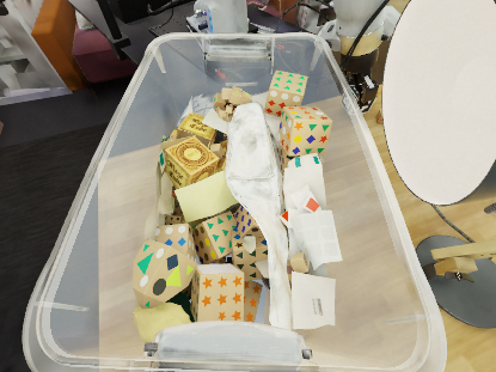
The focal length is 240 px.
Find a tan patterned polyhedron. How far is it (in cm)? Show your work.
Pixel: (154, 264)
Edge pixels: (134, 266), (182, 290)
Apparent size = √((182 - 134)² + (290 - 266)²) = 54 px
Actual size ≈ 6.8 cm
Distance = focal length × actual size / apparent size = 240 × 6.8 / 54 = 30.2 cm
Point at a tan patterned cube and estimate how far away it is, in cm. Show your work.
Pixel: (308, 134)
Edge pixels: (278, 130), (330, 130)
Apparent size = 330 - 278 = 52 px
Actual size ≈ 7.7 cm
Distance = focal length × actual size / apparent size = 240 × 7.7 / 52 = 35.5 cm
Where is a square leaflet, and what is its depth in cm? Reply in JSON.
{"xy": [319, 292], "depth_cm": 30.2}
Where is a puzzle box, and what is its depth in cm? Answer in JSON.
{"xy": [181, 156], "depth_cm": 35.7}
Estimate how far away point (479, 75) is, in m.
0.16
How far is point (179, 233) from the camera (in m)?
0.36
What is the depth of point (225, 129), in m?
0.39
